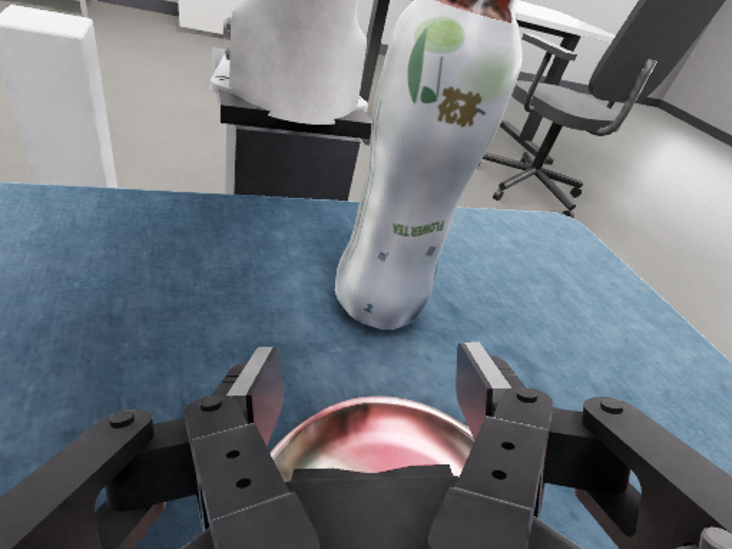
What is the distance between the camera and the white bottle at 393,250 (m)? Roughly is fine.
0.25 m.
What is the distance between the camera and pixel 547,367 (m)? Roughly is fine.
0.30 m.
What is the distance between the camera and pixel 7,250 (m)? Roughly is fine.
0.27 m.
